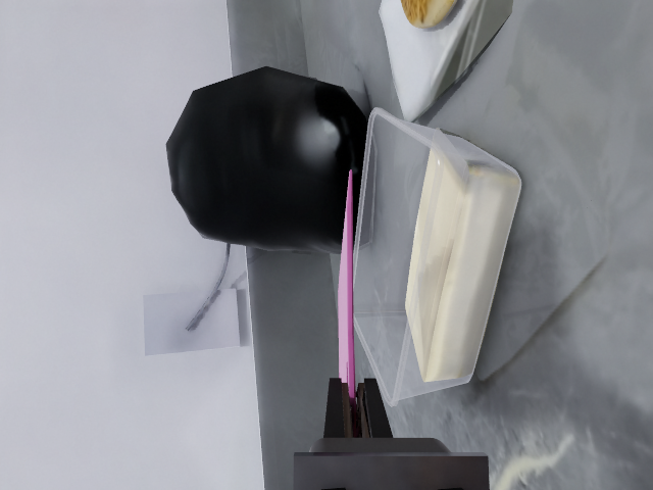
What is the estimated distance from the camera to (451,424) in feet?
1.25

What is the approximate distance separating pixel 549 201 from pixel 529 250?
32 mm

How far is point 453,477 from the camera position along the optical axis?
6.8cm

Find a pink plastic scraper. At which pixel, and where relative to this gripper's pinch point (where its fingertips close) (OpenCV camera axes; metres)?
(347, 312), offset (-0.002, -0.034, 0.002)

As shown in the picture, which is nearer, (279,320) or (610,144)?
(610,144)

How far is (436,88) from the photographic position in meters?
0.36

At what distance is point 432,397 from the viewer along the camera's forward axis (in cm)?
41.1

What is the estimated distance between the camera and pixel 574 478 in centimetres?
25.7

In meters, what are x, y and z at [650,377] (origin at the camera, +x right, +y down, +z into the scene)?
(0.137, 0.056, 0.210)

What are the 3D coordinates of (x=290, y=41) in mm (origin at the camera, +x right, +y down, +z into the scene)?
(-56, -315, 767)

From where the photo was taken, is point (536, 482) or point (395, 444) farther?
point (536, 482)

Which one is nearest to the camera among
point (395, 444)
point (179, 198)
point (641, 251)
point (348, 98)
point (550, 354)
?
point (395, 444)

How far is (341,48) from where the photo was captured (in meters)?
0.60

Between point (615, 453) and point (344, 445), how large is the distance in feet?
0.69

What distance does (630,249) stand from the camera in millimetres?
217

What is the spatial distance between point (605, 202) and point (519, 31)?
11.5 cm

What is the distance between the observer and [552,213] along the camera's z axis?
0.26m

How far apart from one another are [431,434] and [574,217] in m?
0.24
